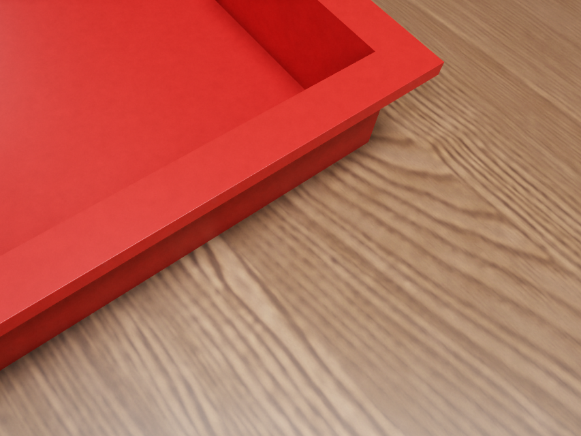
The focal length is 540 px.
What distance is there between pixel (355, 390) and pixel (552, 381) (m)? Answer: 0.088
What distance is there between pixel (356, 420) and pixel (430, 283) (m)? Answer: 0.074
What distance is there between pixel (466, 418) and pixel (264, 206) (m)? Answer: 0.131
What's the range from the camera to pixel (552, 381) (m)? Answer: 0.240
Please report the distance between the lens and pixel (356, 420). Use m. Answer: 0.223
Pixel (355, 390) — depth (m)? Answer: 0.229
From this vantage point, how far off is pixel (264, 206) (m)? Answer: 0.268
